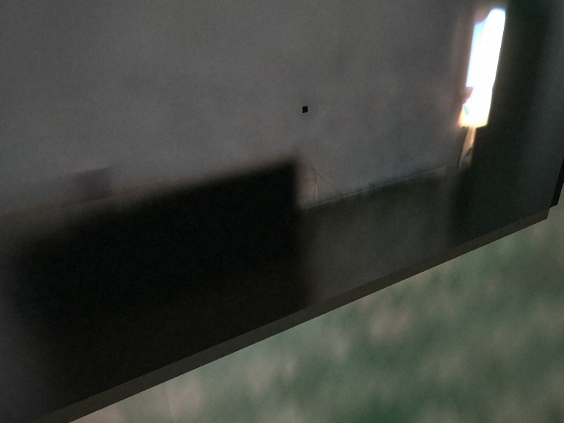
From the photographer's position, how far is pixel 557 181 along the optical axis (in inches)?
127.85
